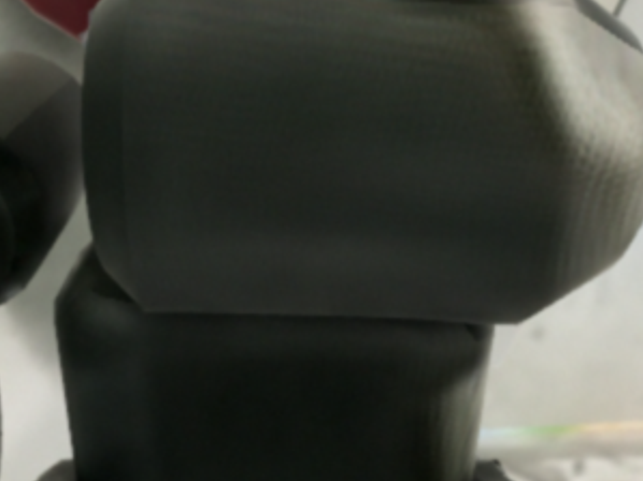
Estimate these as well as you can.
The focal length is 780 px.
Q: From this vantage point, how far off is the spot at pixel (310, 394)?
[1] 1.4 in
[2] 0.3 in
[3] 0.7 in
[4] 2.8 in
A: [4]
Q: What distance separates the spot at pixel (401, 452) from the camera?
[1] 2.9 in
[2] 1.7 in
A: [1]
Q: Tell me: the spot at pixel (95, 355) or the spot at pixel (502, 383), which is nearer the camera?
[1] the spot at pixel (95, 355)
[2] the spot at pixel (502, 383)
A: [1]
Q: how far is the spot at pixel (310, 394) from the spot at pixel (205, 308) in real life
Measure in inches.
A: 0.5 in
